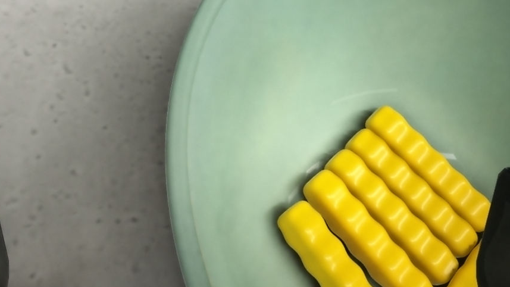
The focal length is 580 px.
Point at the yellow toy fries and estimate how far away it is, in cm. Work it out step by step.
Location: (464, 202)
Edge pixels: (421, 178), (443, 156)
Size in the image = √((443 - 421)² + (178 - 156)²) = 31 px
Actual size ≈ 1.1 cm
Distance = focal length · actual size / size in the image = 580 · 1.1 / 31 = 20.6 cm
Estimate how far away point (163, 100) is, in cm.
21.4
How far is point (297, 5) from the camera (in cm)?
17.8
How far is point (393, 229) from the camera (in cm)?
19.1
